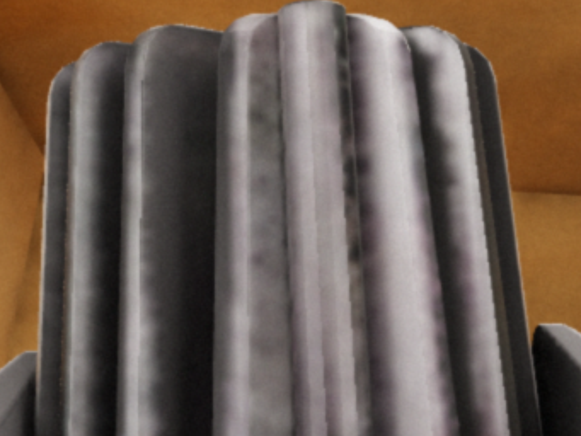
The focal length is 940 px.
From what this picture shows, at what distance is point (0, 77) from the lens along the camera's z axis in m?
0.304

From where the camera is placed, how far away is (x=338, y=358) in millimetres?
70

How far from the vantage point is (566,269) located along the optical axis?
1.211ft

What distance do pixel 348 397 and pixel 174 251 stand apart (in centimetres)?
1.7

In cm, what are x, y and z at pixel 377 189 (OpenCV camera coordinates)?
(0.7, -0.2, 7.3)

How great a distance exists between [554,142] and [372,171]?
10.62 inches

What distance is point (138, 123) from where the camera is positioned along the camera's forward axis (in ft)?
0.241

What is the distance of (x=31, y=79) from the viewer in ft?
0.997

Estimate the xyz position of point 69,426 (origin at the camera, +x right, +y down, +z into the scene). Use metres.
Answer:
(-0.017, 0.016, 0.076)

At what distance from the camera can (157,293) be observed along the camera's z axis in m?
0.073

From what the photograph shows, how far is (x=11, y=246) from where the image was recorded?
13.61 inches

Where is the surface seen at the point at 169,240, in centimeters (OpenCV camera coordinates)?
(-1.0, 0.2, 7.4)

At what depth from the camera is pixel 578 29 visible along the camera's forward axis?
25.3 cm

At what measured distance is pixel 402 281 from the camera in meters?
0.072
